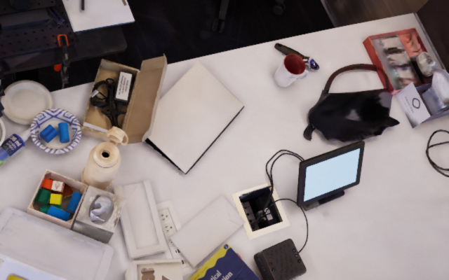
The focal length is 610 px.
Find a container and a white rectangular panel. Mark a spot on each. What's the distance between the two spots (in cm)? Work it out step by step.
Container: pixel (95, 215), depth ≈ 167.8 cm
White rectangular panel: pixel (197, 230), depth ≈ 189.0 cm
Offset in the image plane ≈ 28.3 cm
Depth offset = 189.0 - 167.8 = 21.2 cm
Straight-line distance = √(offset in the image plane² + depth offset²) = √(28.3² + 21.2²) = 35.4 cm
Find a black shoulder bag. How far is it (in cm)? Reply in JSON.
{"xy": [338, 113], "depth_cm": 220.2}
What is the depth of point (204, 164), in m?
2.00
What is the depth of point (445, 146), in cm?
234.2
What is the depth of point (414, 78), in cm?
240.0
